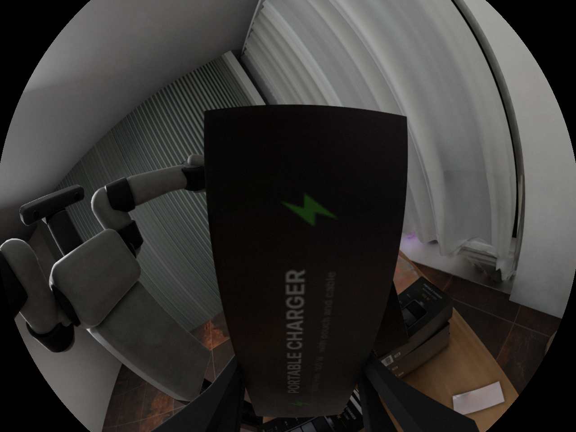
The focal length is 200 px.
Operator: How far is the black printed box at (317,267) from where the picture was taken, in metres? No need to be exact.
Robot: Looks like 0.06 m.
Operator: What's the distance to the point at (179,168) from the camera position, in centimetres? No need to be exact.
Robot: That's 47 cm.
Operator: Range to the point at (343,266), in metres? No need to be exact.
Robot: About 0.06 m from the camera.
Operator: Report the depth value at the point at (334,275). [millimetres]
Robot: Roughly 62 mm from the viewpoint.
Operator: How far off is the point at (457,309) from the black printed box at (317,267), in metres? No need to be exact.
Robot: Roughly 1.44 m in a straight line.
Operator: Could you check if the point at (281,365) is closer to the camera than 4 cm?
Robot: no
